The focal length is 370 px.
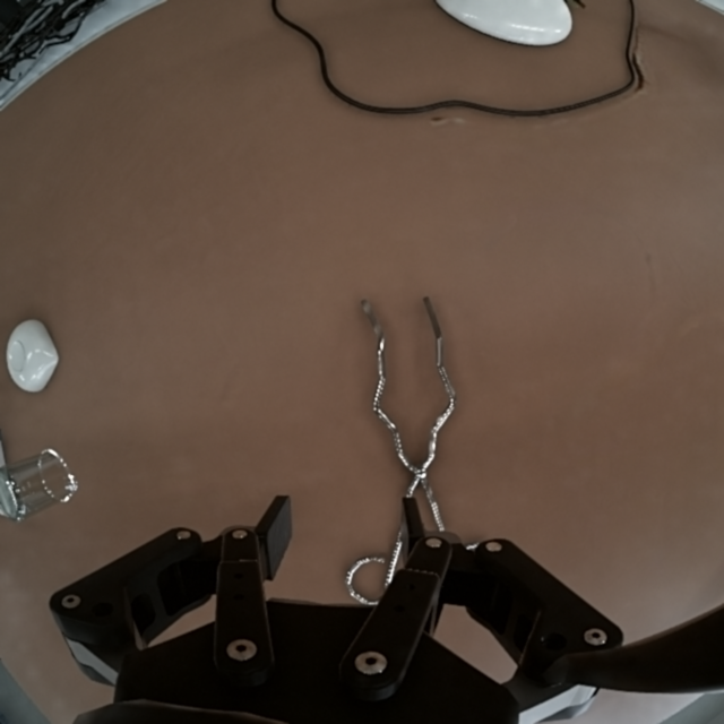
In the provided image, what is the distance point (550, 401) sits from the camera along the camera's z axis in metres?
0.24

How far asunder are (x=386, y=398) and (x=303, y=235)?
124 millimetres

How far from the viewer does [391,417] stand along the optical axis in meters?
0.25

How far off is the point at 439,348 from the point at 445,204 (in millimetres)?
103

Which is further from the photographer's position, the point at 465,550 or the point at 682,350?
the point at 682,350

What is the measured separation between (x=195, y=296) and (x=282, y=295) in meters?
0.07

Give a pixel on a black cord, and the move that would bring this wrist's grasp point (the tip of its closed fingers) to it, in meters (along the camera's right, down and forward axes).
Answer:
[528,113], offset (0.138, -0.263, 0.070)

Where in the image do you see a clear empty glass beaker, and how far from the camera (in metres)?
(26, 476), 0.209 metres

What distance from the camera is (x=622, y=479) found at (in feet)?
0.80

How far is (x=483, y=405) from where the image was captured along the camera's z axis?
0.800 feet

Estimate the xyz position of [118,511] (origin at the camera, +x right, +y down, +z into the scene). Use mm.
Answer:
(-215, 132, 260)

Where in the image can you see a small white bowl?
(28, 370)

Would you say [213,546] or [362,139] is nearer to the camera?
[213,546]

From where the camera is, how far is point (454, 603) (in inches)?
3.86

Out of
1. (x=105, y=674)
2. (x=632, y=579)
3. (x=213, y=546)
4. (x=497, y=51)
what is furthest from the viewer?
(x=632, y=579)

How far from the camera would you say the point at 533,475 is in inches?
9.65

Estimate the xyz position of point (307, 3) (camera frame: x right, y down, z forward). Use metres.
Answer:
(-0.051, -0.336, 0.229)

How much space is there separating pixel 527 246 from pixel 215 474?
282 mm

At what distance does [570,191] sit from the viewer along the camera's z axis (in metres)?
0.23

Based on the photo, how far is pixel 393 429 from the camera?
0.23 metres
